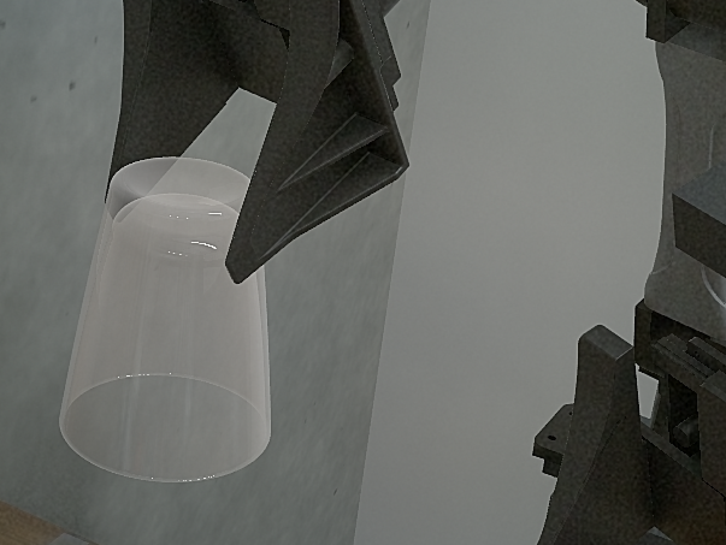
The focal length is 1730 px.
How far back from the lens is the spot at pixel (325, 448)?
192 cm, roughly.
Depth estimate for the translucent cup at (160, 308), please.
Around 63 cm.
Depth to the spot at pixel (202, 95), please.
I'd estimate 69 cm.
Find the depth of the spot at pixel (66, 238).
I'd estimate 132 cm.
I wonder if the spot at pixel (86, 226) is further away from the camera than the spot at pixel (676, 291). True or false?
true
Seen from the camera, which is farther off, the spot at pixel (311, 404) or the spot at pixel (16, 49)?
The spot at pixel (311, 404) is more distant.
